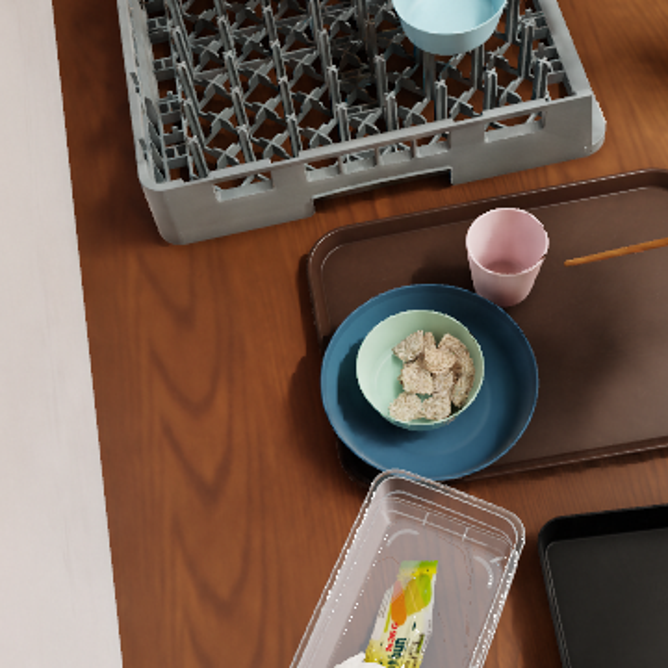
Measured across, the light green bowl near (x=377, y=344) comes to 12 cm.
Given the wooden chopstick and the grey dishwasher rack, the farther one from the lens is the grey dishwasher rack.
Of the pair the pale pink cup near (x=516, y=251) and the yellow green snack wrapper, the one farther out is the pale pink cup.
